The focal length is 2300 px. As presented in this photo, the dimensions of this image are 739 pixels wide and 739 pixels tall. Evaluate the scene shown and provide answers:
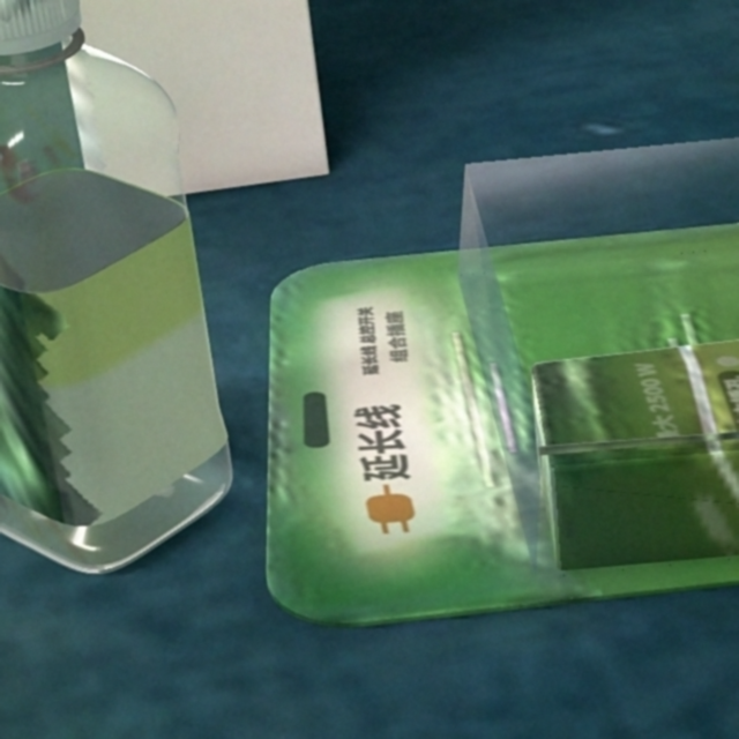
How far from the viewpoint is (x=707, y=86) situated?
2.735ft

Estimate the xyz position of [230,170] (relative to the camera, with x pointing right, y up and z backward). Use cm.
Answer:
(-4.8, 6.9, -79.7)

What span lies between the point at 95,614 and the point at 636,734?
14.8 centimetres

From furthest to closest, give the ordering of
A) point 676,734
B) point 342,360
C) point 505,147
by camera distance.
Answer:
point 505,147
point 342,360
point 676,734

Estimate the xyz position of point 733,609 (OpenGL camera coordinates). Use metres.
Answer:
(0.090, -0.059, -0.571)

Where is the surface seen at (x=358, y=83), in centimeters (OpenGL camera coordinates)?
(-0.4, 10.7, -86.5)

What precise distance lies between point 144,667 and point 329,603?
0.163 ft

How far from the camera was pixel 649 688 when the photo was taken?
54.8cm

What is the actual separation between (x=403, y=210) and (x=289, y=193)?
44 millimetres

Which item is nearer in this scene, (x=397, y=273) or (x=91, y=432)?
(x=91, y=432)

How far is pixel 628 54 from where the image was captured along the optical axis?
864 mm

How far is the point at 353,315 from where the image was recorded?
0.711 m

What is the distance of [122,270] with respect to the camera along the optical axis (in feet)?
1.880

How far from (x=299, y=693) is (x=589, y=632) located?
0.073 meters

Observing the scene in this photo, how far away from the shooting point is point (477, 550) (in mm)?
599

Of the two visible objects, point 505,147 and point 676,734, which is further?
point 505,147

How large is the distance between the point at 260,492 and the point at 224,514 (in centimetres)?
1.3

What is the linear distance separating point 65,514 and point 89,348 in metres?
0.049

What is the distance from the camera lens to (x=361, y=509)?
2.035 feet

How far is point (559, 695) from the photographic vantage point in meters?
0.549

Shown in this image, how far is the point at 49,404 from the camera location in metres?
0.578

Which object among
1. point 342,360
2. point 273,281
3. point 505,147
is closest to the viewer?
point 342,360

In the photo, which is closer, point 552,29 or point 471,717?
point 471,717
